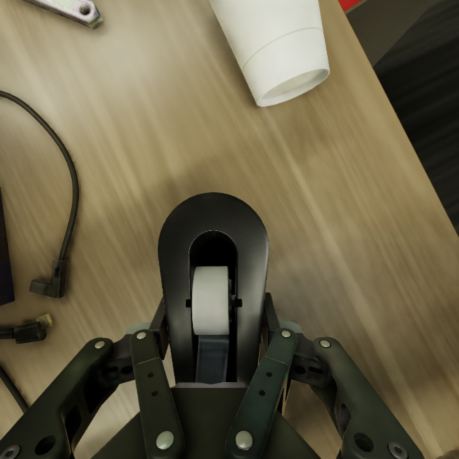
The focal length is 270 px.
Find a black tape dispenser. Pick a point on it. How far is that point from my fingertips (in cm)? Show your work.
Where the fingertips would meet: at (217, 301), depth ≈ 18.7 cm
Black tape dispenser: at (205, 261), depth ≈ 19.4 cm
Ahead = object depth − fingertip depth = 19.4 − 18.7 = 0.7 cm
Right of the fingertips ≈ -0.9 cm
Down from the fingertips ≈ -2.7 cm
Total distance = √(ahead² + right² + down²) = √(0.7² + (-0.9)² + (-2.7)²) = 2.9 cm
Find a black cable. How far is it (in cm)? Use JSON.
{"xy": [61, 266], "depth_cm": 22.4}
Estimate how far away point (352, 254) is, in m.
0.25
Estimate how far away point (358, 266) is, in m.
0.25
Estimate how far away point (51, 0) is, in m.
0.23
